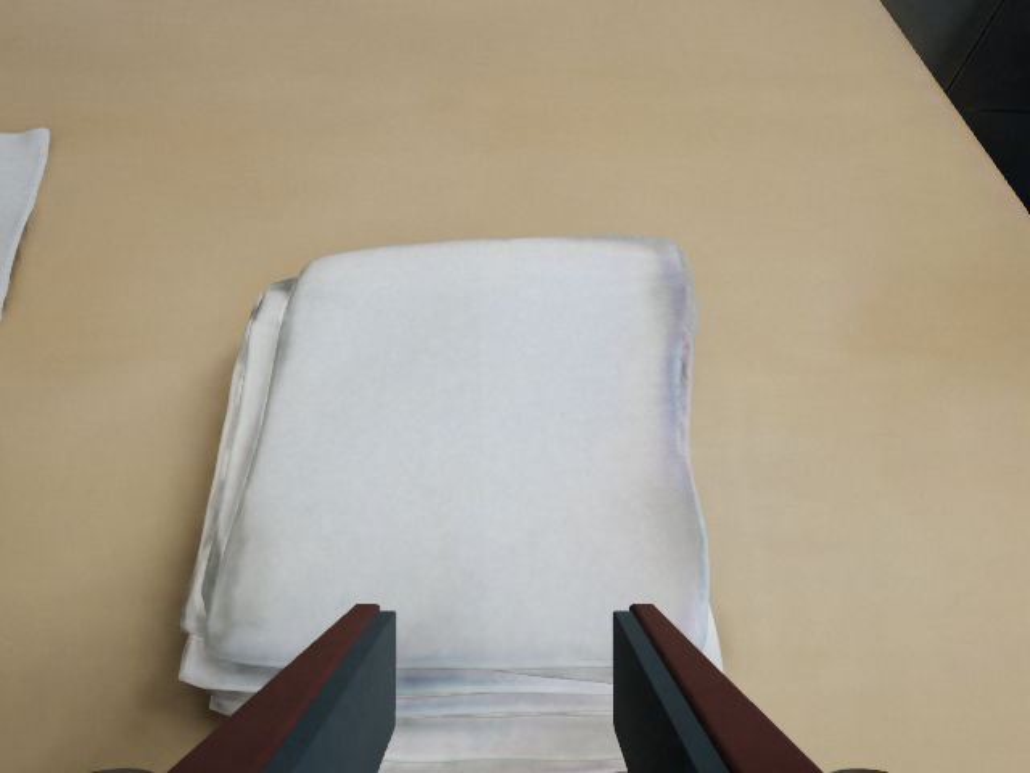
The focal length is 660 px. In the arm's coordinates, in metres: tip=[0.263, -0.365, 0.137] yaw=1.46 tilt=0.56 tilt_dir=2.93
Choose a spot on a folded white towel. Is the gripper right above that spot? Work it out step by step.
Folded white towel: pixel (464, 509)
Where the gripper would land: (484, 753)
Gap right in the picture ≈ -0.010 m
Gap up in the picture ≈ 0.063 m
Picture right, in the arm's axes = (cos(yaw), sin(yaw)) = (cos(1.46), sin(1.46)) = (0.111, 0.994)
Picture up, in the arm's axes = (-sin(yaw), cos(yaw)) = (-0.994, 0.111)
Move = gap right × picture right + gap up × picture up = -0.010 × (0.111, 0.994) + 0.063 × (-0.994, 0.111) = (-0.064, -0.003) m
New position = tip + move = (0.263, -0.365) + (-0.064, -0.003) = (0.199, -0.368) m
Distance to move = √((-0.064)² + (-0.003)²) = 0.064 m
Lined up (within 0.02 m)? 0.064 ≥ 0.02, so no
